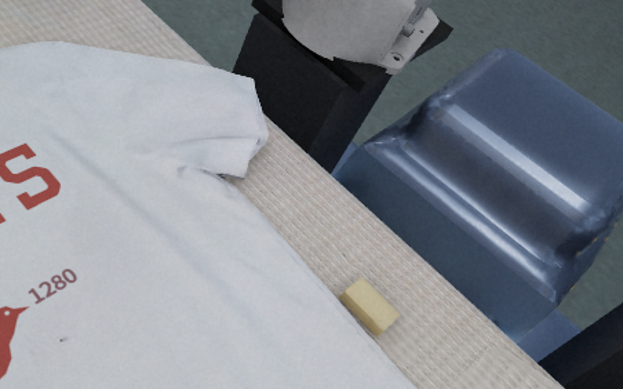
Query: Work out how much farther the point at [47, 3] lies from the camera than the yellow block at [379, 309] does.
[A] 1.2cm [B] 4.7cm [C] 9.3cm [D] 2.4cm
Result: C
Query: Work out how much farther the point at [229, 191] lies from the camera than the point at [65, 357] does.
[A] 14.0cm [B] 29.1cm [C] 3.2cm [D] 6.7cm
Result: A
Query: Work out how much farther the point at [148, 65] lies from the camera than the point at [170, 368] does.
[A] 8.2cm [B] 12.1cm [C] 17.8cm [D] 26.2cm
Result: C
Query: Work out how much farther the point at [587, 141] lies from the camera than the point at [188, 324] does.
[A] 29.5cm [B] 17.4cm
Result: A
